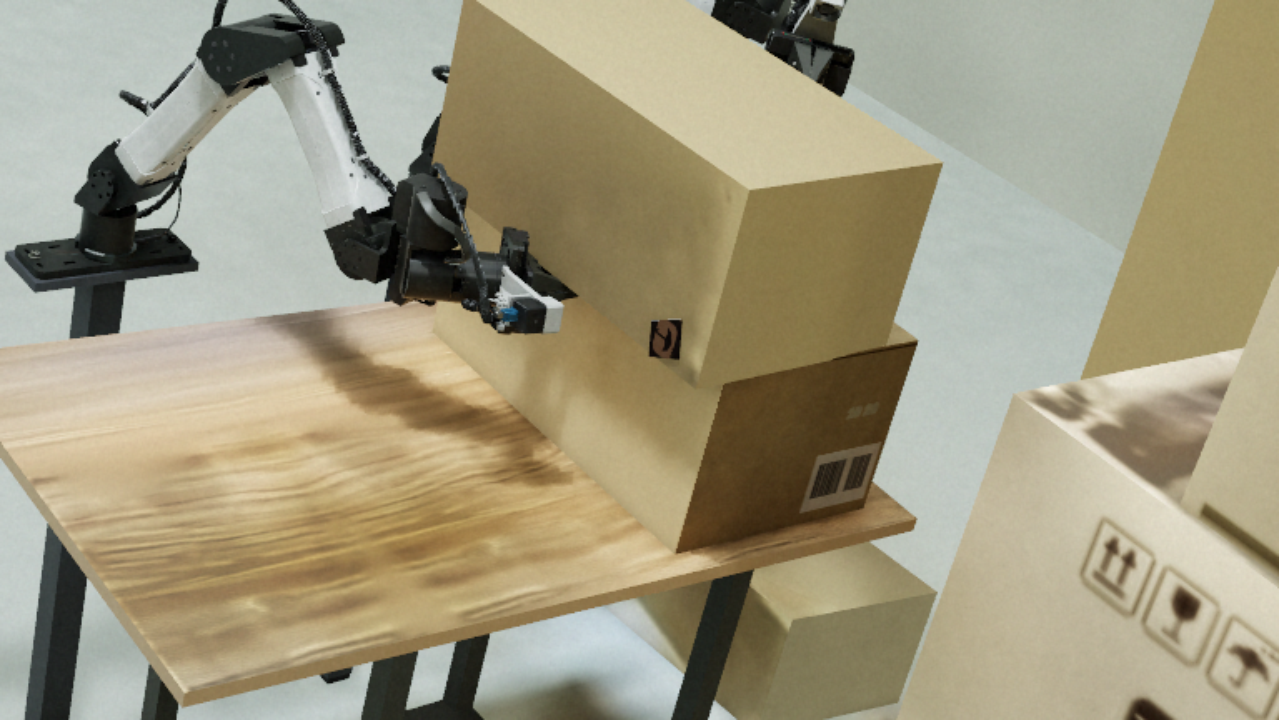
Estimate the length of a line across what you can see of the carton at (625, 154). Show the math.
Actual size ≈ 56.5 cm
Edge pixels: (454, 47), (892, 321)
Apparent size = √((892 − 454)² + (321 − 47)²) = 517 px
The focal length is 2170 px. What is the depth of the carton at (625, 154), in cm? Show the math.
Distance = focal length × actual size ÷ apparent size = 2170 × 56.5 ÷ 517 = 237.1 cm
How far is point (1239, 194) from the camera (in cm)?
346.0
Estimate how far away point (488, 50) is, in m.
2.346
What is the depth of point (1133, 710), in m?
1.830
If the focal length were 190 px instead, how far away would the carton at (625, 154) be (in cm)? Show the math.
Distance = focal length × actual size ÷ apparent size = 190 × 56.5 ÷ 517 = 20.8 cm
